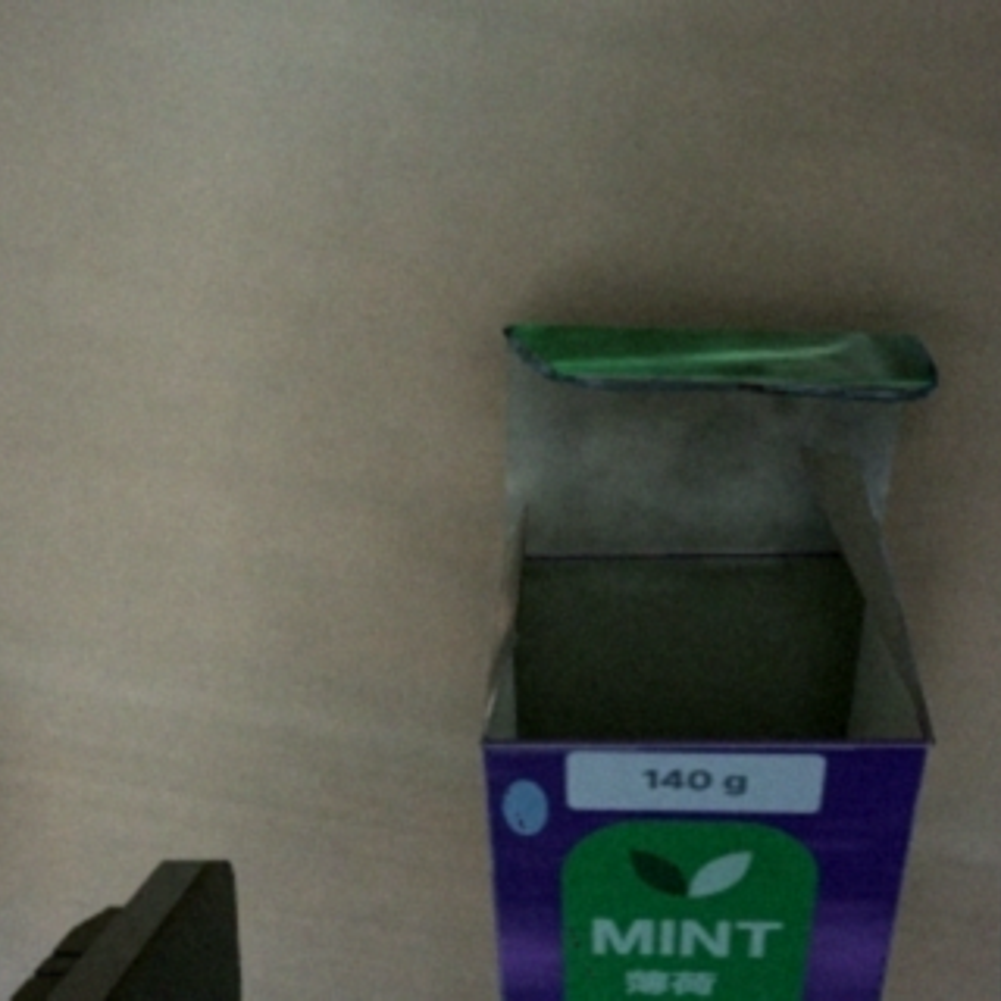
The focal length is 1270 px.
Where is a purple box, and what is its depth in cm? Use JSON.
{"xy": [674, 711], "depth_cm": 20.9}
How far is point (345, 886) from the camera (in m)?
0.237
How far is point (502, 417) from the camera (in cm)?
18.1
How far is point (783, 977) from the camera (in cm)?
18.1
